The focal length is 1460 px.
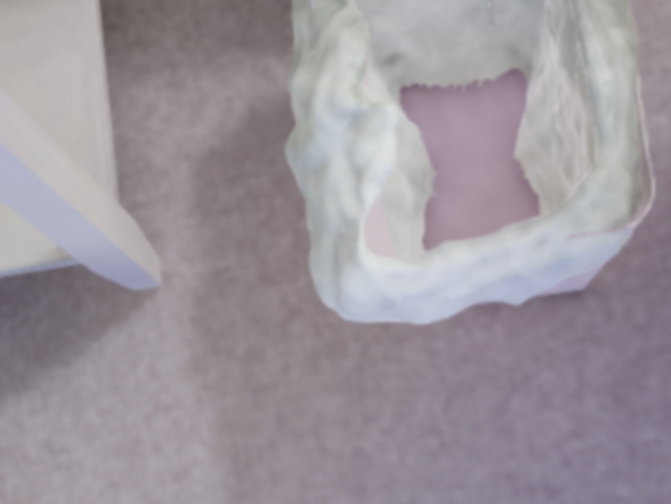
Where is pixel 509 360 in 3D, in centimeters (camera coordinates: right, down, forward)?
(12.3, 7.7, 105.0)

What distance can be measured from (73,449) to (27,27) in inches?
12.37

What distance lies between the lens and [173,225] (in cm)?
110.5

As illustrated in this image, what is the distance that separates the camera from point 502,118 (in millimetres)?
1089

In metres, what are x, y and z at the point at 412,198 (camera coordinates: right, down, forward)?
(0.052, -0.037, 1.015)

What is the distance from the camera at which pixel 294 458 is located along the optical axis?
1052mm

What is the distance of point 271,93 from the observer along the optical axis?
1.120 meters

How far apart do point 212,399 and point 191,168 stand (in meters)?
0.180

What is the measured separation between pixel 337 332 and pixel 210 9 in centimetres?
27.8

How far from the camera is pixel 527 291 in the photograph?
0.837 meters

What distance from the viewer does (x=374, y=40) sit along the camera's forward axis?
101.6 centimetres

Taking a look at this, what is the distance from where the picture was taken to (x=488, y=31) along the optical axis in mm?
1028

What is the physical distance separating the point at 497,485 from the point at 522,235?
11.75 inches

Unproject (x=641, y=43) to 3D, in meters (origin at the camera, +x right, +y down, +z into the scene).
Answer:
(0.223, -0.153, 1.092)

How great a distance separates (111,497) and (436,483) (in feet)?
0.778

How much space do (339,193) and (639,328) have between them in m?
0.331

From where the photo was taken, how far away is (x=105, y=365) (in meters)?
1.086

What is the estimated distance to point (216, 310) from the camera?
1085 mm
